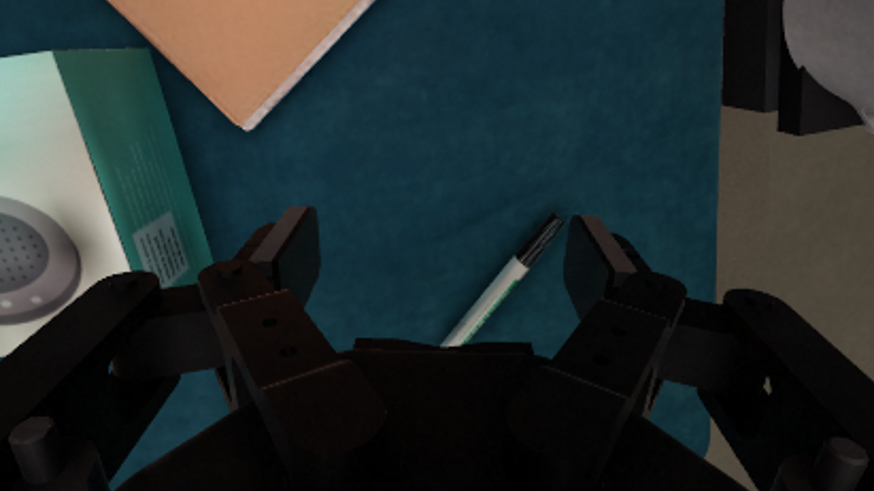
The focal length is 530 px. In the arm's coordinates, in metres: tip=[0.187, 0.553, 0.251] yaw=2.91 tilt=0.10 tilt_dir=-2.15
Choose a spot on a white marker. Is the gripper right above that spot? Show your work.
White marker: pixel (477, 315)
Going straight down, the gripper lands at: (431, 128)
Error right in the picture ~ 0.040 m
Error up in the picture ~ -0.143 m
Picture right, in the arm's axes = (cos(yaw), sin(yaw)) = (cos(2.91), sin(2.91)) = (-0.973, 0.230)
Picture up, in the arm's axes = (-sin(yaw), cos(yaw)) = (-0.230, -0.973)
Move = error right * picture right + error up * picture up = 0.040 * (-0.973, 0.230) + (-0.143) * (-0.230, -0.973) = (-0.006, 0.148) m
New position = tip + move = (0.187, 0.553) + (-0.006, 0.148) = (0.181, 0.701) m
Length of the move = sqrt((-0.006)**2 + 0.148**2) = 0.148 m
Lined up (within 0.02 m)? 0.148 >= 0.02, so no
